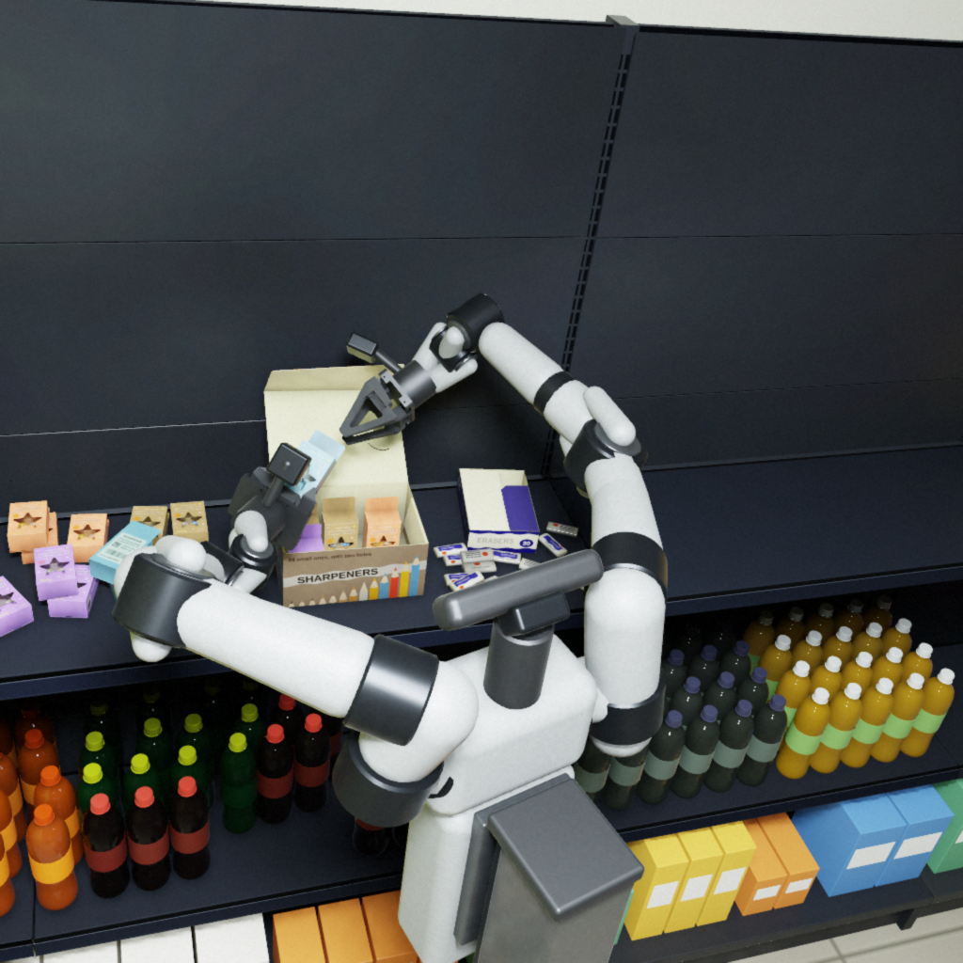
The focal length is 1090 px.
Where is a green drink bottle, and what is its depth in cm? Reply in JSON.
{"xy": [235, 822], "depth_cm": 192.3}
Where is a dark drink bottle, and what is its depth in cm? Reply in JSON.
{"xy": [99, 829], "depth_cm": 171.4}
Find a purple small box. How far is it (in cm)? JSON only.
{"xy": [47, 564], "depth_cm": 154.9}
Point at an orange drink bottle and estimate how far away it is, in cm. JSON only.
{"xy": [55, 892], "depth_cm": 176.1}
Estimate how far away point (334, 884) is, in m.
1.897
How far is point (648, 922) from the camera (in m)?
2.196
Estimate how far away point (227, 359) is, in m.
1.621
